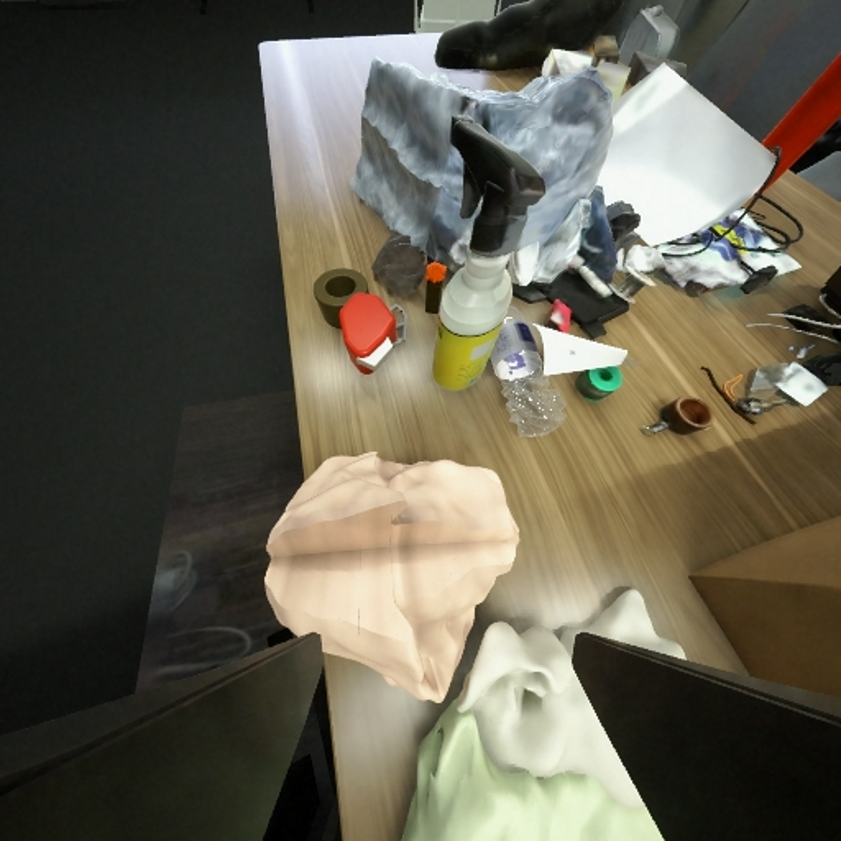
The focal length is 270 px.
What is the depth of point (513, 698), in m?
0.21
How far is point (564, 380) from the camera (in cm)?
39.4
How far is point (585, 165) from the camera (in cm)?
29.4
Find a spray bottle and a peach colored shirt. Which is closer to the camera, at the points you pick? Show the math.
Spray bottle: pixel (468, 352), depth ≈ 30.1 cm
Peach colored shirt: pixel (329, 531), depth ≈ 19.5 cm
Compare the depths: 19.5 < 30.1
Closer to the camera: peach colored shirt
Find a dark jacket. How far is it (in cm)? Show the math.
Location: (518, 36)
Edges: (437, 44), (607, 25)
Span in the image = √((607 − 437)² + (44 − 25)²) = 171 px
Actual span ≈ 50.6 cm
Depth = focal length × actual span / span in the image = 270 × 50.6 / 171 = 79.9 cm
